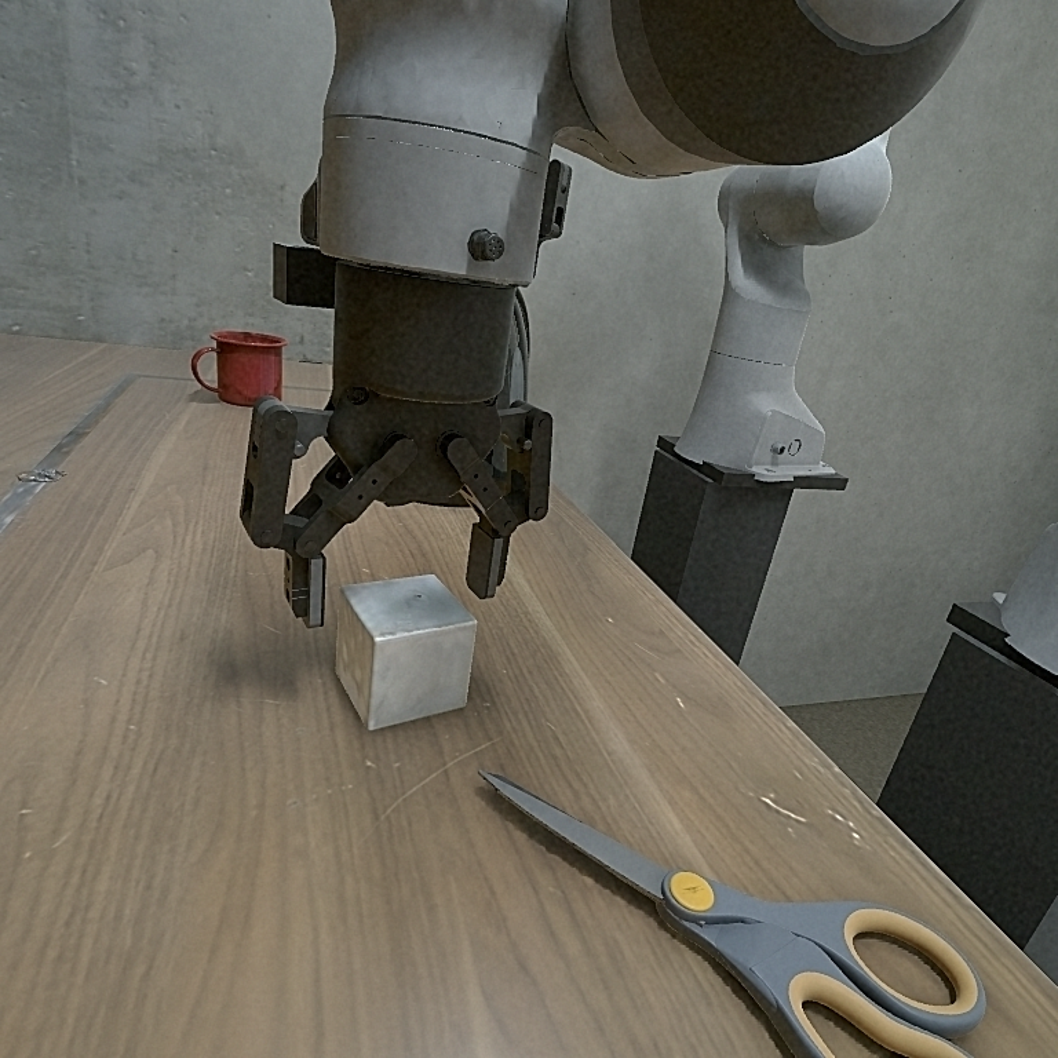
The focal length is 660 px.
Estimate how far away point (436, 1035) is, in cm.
20.2
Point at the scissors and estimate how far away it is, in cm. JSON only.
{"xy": [755, 949], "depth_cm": 23.0}
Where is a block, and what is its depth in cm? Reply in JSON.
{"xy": [386, 657], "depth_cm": 30.9}
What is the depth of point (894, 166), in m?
1.390
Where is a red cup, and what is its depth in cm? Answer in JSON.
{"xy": [252, 356], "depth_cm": 81.4}
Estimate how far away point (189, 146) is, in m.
1.009
